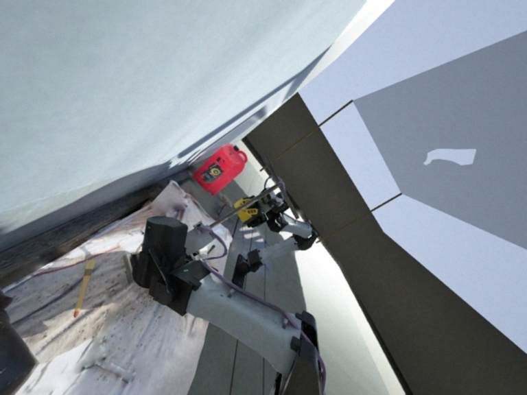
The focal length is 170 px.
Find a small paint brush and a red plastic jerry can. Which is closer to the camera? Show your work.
Small paint brush: pixel (88, 269), depth ≈ 40.6 cm
Red plastic jerry can: pixel (231, 160), depth ≈ 102.7 cm
Depths: 40.6 < 102.7
Closer to the camera: small paint brush
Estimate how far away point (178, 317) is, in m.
0.515
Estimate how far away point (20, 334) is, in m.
0.290
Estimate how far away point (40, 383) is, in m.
0.280
